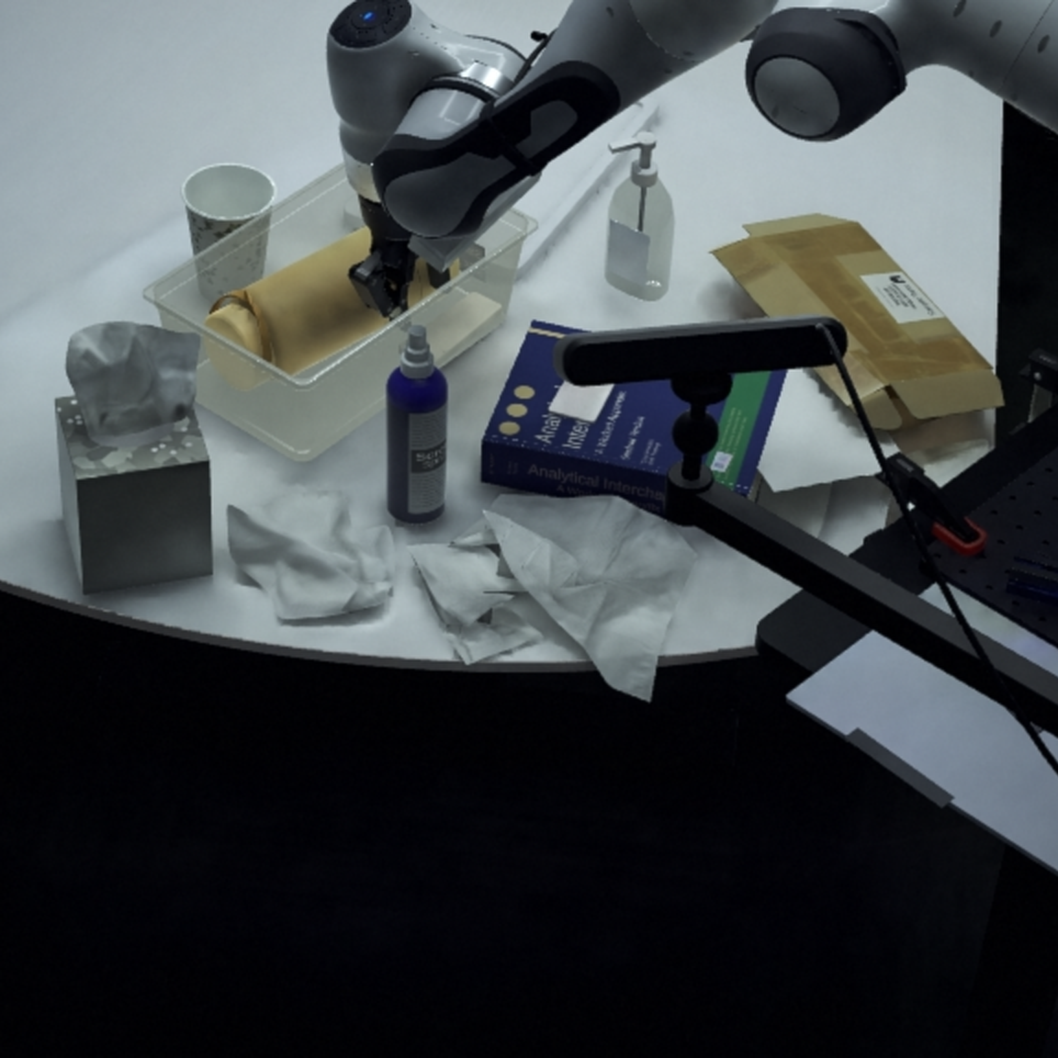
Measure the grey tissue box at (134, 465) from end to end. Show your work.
True size ~ 22.9 cm
Opposite edges: (122, 321), (144, 585)
Size in pixels = sqrt((144 - 122)**2 + (585 - 321)**2) = 265 px
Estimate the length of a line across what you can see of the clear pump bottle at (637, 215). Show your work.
True size ~ 6.4 cm
Opposite edges: (608, 215), (675, 217)
Size in pixels = sqrt((675 - 608)**2 + (217 - 215)**2) = 67 px
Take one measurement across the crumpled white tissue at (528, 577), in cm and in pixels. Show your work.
True size ~ 22.9 cm
Opposite edges: (409, 553), (675, 607)
Size in pixels = sqrt((675 - 409)**2 + (607 - 553)**2) = 271 px
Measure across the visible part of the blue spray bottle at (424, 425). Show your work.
True size ~ 5.2 cm
Opposite edges: (386, 425), (448, 425)
Size in pixels = 448 - 386 = 62 px
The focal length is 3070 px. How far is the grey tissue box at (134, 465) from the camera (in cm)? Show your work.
Distance from the camera = focal length * true size / size in pixels = 3070 * 22.9 / 265 = 265.3 cm
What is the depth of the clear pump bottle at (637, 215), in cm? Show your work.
Distance from the camera = focal length * true size / size in pixels = 3070 * 6.4 / 67 = 293.3 cm
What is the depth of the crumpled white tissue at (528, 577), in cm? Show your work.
Distance from the camera = focal length * true size / size in pixels = 3070 * 22.9 / 271 = 259.4 cm
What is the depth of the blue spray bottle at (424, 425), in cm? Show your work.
Distance from the camera = focal length * true size / size in pixels = 3070 * 5.2 / 62 = 257.5 cm
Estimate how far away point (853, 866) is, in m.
3.35
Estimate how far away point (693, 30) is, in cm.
229.3
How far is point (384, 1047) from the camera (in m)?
3.13
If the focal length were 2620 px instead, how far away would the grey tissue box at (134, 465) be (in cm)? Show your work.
Distance from the camera = focal length * true size / size in pixels = 2620 * 22.9 / 265 = 226.4 cm
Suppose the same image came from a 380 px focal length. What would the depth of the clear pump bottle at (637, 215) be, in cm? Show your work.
Distance from the camera = focal length * true size / size in pixels = 380 * 6.4 / 67 = 36.3 cm
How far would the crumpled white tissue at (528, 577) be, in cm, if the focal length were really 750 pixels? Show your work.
Distance from the camera = focal length * true size / size in pixels = 750 * 22.9 / 271 = 63.4 cm
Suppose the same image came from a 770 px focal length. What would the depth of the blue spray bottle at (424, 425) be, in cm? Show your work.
Distance from the camera = focal length * true size / size in pixels = 770 * 5.2 / 62 = 64.6 cm
